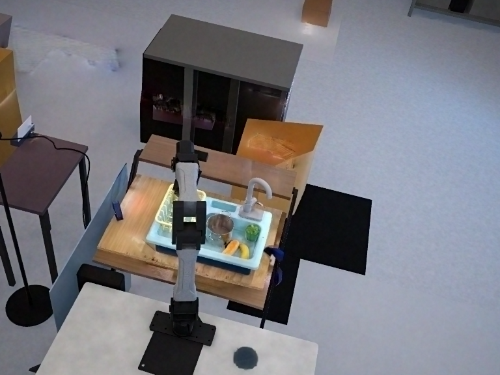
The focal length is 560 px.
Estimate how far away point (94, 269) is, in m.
1.851
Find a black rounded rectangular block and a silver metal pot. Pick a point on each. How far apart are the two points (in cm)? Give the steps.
Black rounded rectangular block: at (112, 277), depth: about 183.8 cm
Silver metal pot: at (222, 229), depth: about 198.8 cm
Difference across the image: about 38.3 cm
Depth difference = 198.8 - 183.8 = 15.0 cm
Straight-line distance = sqrt(difference across the image^2 + depth difference^2) = sqrt(38.3^2 + 15.0^2) = 41.1 cm
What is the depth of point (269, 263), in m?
1.959
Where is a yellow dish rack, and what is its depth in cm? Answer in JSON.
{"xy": [160, 208], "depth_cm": 186.5}
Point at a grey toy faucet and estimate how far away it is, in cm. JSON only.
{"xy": [255, 214], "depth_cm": 197.4}
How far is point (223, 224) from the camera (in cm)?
198.7
